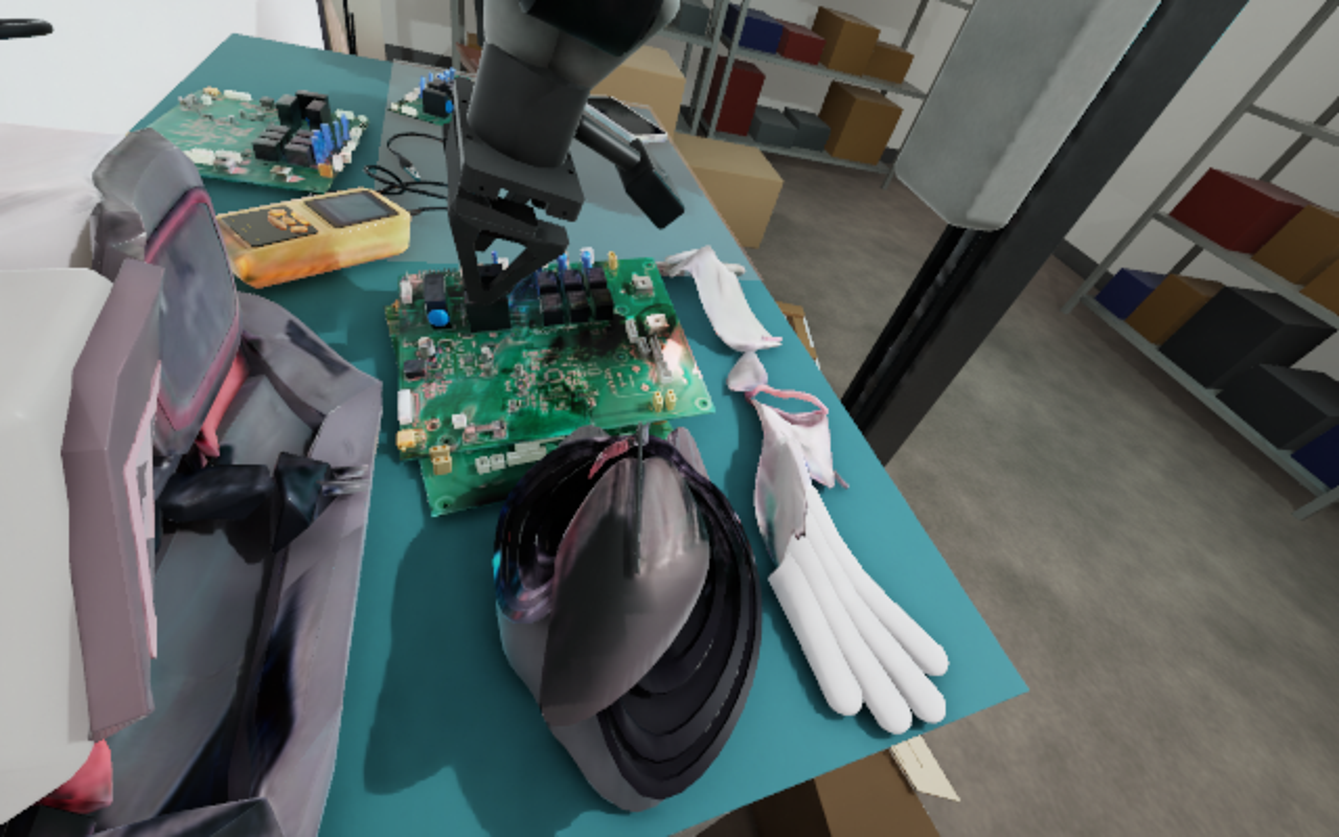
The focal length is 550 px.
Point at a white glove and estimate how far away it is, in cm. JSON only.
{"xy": [844, 647], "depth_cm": 30.1}
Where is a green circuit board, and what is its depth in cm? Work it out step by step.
Pixel: (551, 383)
Opposite edges: (399, 366), (679, 323)
Apparent size = √((679 - 399)² + (366 - 323)²) = 283 px
True size ≈ 20.2 cm
Depth = focal length × true size / apparent size = 550 × 20.2 / 283 = 39.3 cm
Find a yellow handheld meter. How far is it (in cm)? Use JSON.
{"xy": [270, 243], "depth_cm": 40.1}
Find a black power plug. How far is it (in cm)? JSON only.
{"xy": [235, 488], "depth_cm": 22.0}
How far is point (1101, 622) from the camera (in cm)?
134.8
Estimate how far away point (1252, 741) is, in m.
1.207
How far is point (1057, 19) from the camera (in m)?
0.540
